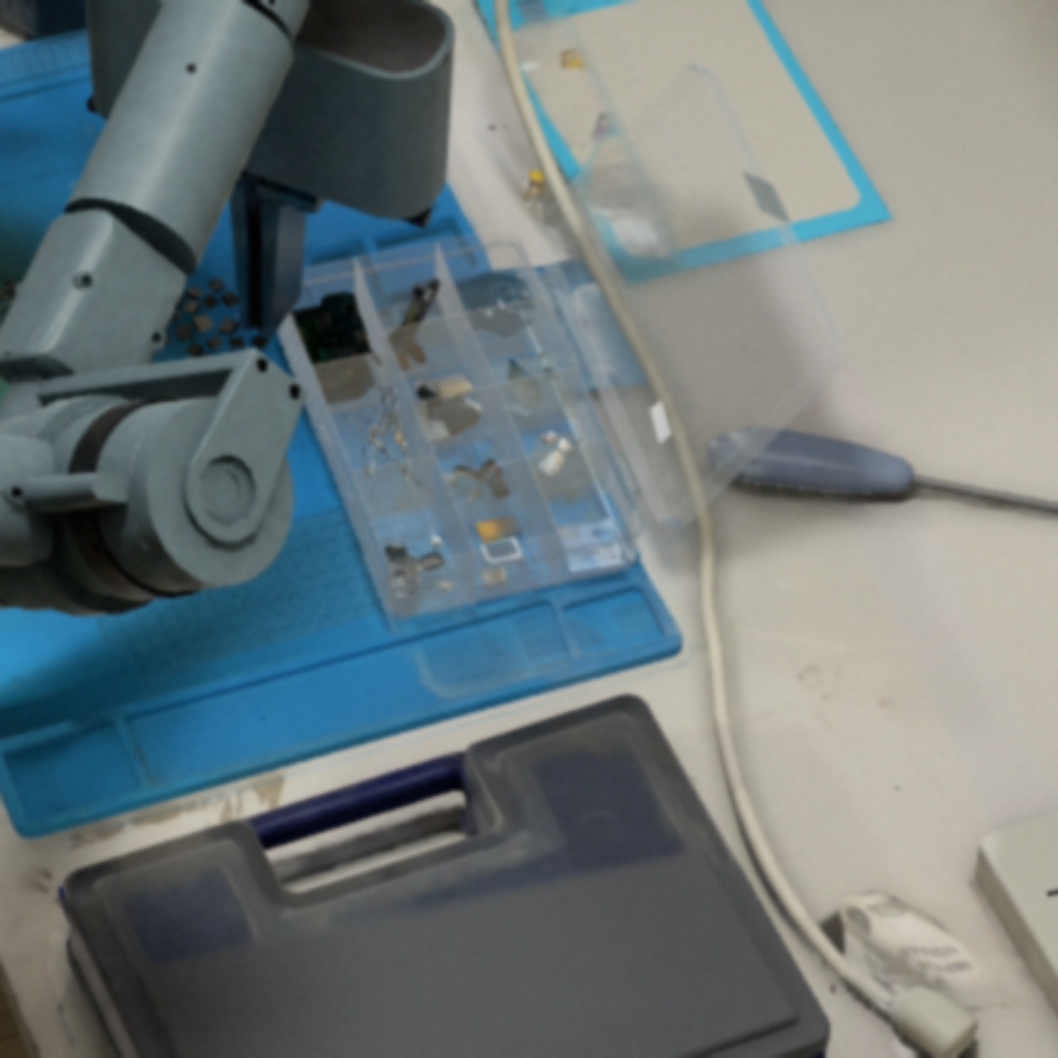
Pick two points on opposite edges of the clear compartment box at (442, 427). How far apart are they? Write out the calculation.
Physical size: about 11.9 cm
Opposite edges: (333, 470), (580, 373)
Size in pixels = sqrt((580 - 333)^2 + (470 - 373)^2) = 265 px
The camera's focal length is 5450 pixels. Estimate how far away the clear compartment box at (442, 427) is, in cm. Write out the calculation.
Depth = focal length * physical size / size in pixels = 5450 * 11.9 / 265 = 244.7 cm
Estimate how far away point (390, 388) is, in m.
2.378
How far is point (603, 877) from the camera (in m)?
2.173
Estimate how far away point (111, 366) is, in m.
1.980
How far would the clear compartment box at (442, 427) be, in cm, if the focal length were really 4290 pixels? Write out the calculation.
Depth = focal length * physical size / size in pixels = 4290 * 11.9 / 265 = 192.6 cm
